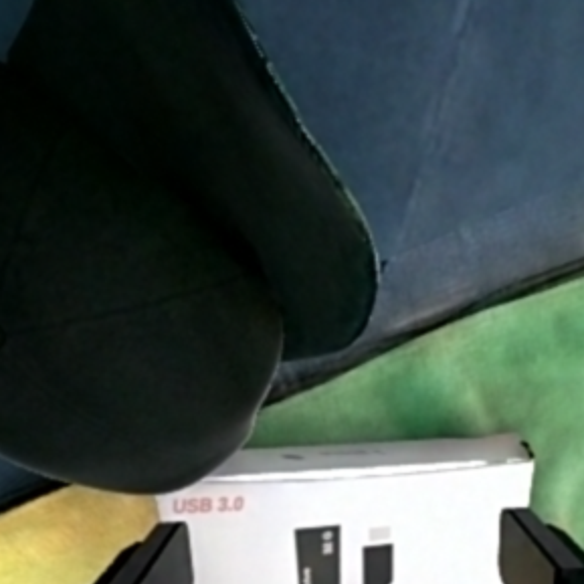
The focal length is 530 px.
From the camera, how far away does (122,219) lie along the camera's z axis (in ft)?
0.680

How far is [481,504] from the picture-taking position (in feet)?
0.857

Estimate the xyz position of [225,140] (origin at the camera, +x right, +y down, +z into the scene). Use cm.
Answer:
(-2.1, -4.7, 21.0)

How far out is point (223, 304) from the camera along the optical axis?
0.721 feet

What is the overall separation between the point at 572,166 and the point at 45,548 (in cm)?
36.6

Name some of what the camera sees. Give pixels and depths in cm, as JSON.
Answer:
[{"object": "black cap", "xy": [122, 342], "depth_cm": 19.6}]

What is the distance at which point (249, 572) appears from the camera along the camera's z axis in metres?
0.274

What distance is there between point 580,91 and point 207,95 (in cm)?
17.2

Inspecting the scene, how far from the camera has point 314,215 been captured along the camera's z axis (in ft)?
0.633

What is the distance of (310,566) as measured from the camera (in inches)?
10.73

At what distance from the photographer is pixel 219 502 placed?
0.881 feet

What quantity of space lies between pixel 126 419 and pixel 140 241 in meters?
0.064

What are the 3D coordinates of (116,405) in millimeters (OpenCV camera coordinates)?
(-62, 44, 198)

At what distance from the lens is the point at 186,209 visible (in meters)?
0.230
